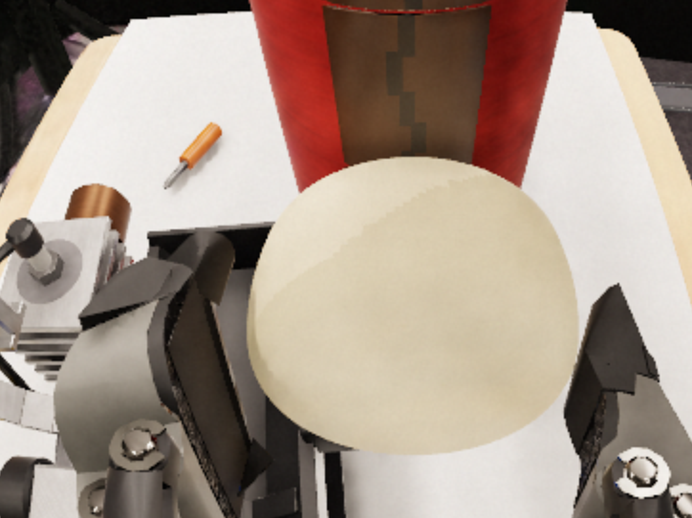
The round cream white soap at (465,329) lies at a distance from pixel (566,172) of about 37 centimetres.
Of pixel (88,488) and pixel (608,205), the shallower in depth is pixel (88,488).
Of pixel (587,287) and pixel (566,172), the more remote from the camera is pixel (566,172).
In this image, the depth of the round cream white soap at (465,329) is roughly 10 centimetres.
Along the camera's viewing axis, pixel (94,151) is 49 centimetres out.
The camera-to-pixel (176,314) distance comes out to 10 centimetres.
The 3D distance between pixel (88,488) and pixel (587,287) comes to 35 centimetres.
